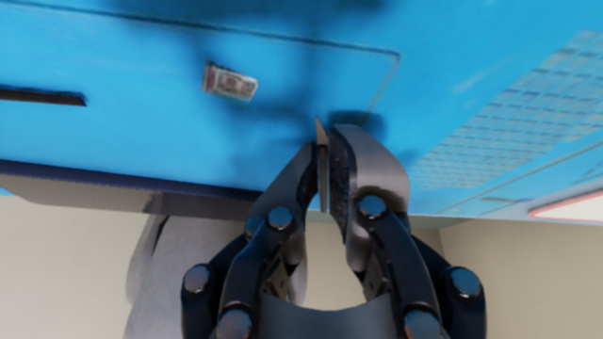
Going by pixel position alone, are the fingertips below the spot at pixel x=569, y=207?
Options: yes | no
no

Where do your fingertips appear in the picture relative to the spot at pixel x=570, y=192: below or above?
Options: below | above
above

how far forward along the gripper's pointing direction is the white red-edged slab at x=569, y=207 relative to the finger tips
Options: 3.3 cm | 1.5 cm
3.3 cm

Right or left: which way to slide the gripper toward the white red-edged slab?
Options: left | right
right

